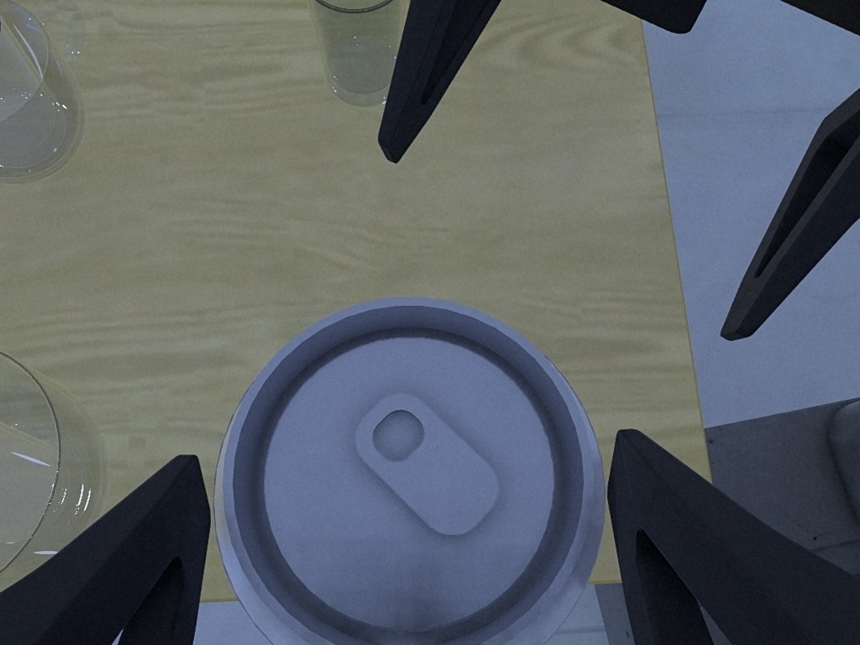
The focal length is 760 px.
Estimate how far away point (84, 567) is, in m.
0.080
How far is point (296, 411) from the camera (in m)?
0.121
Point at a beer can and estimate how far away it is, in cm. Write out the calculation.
Position in the image: (427, 527)
Endpoints: (216, 471), (603, 471)
Size in the image = 603 - 216 = 387 px
Real size: about 5.8 cm
Depth = focal length * real size / size in the image = 760 * 5.8 / 387 = 11.4 cm
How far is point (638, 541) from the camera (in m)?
0.105
